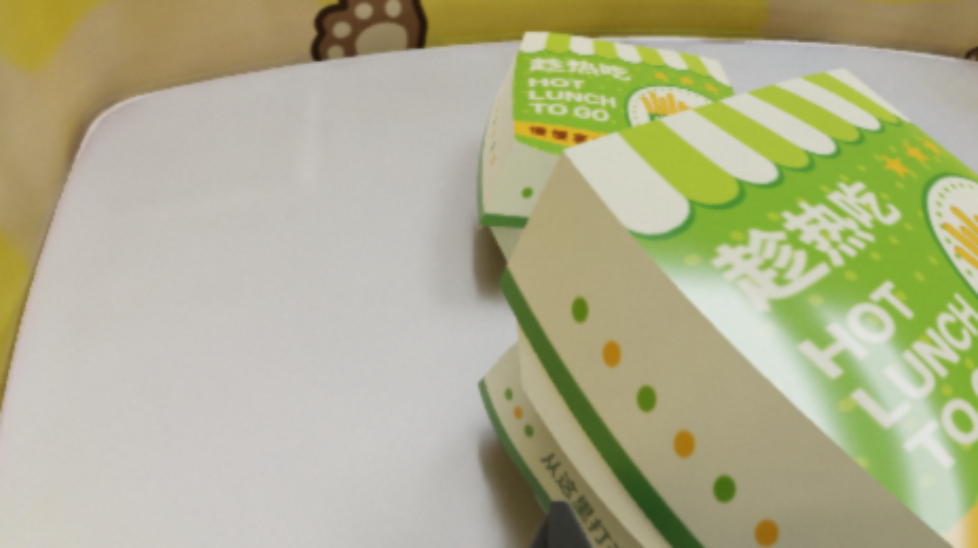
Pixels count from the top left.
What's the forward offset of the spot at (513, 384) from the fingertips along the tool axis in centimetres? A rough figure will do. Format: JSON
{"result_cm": 7}
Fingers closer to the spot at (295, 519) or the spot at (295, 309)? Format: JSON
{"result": "spot at (295, 519)"}
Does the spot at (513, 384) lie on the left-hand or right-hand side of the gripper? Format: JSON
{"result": "left"}
